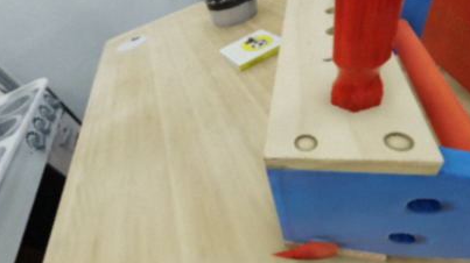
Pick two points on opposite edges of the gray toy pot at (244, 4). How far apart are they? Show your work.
Real size ≈ 11.7 cm
Edge pixels: (211, 19), (257, 2)
Size in the image = √((257 - 211)² + (19 - 2)²) = 49 px
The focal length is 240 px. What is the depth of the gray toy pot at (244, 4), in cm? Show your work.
Depth = focal length · real size / size in the image = 240 · 11.7 / 49 = 57.3 cm
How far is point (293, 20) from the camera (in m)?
0.214
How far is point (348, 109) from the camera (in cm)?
12.1
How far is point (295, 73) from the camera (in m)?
0.156
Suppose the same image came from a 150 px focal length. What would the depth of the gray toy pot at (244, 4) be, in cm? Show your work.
Depth = focal length · real size / size in the image = 150 · 11.7 / 49 = 35.8 cm
